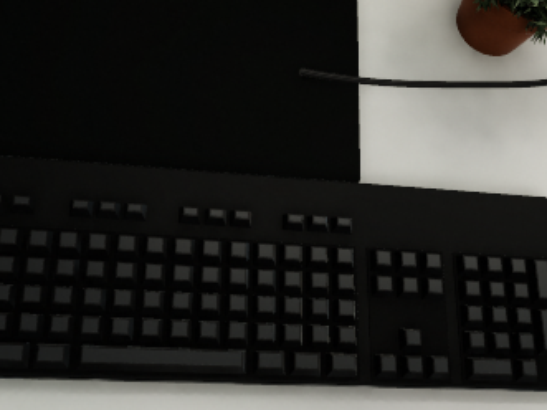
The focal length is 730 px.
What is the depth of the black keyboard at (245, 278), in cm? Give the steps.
Real size: about 15.5 cm
Endpoints: (240, 384), (250, 175)
Size in the image = sqrt((250 - 240)^2 + (384 - 175)^2) = 209 px
Depth = focal length * real size / size in the image = 730 * 15.5 / 209 = 54.1 cm
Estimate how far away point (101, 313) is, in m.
0.50
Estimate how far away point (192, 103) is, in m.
0.57
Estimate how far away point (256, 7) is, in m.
0.61
